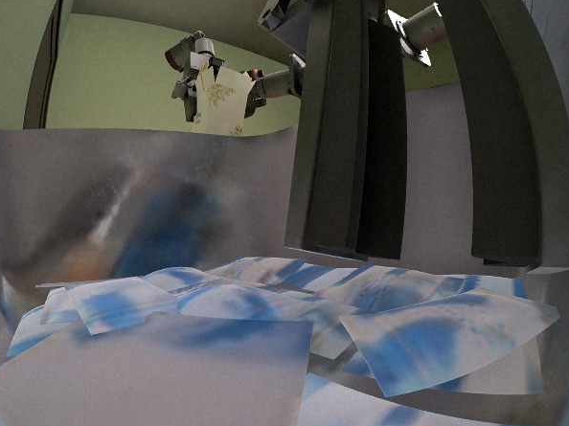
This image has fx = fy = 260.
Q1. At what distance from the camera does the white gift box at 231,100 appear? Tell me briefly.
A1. 311 mm or so.

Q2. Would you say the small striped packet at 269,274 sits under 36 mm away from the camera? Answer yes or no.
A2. No.

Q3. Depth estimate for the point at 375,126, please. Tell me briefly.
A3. Looks like 48 mm.

